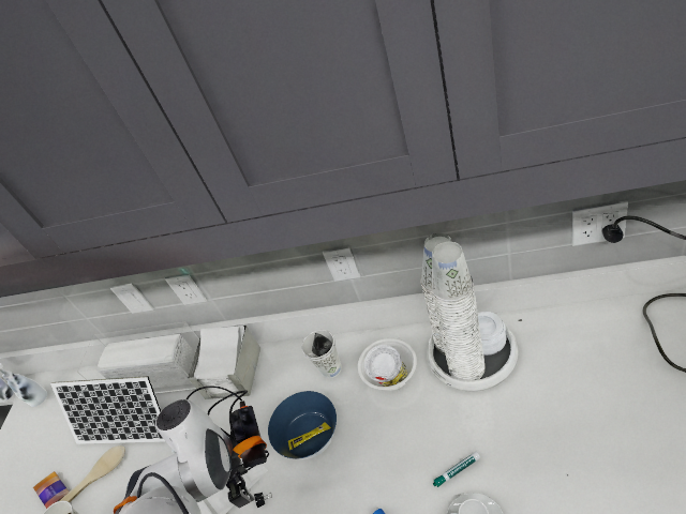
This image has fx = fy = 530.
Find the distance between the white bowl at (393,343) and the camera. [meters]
1.42
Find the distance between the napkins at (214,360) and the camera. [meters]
1.48
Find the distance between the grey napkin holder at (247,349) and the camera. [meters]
1.50
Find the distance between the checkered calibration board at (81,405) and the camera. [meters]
1.46
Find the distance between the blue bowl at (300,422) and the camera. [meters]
1.38
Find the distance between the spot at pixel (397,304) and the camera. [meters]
1.44
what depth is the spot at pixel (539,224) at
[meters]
1.24
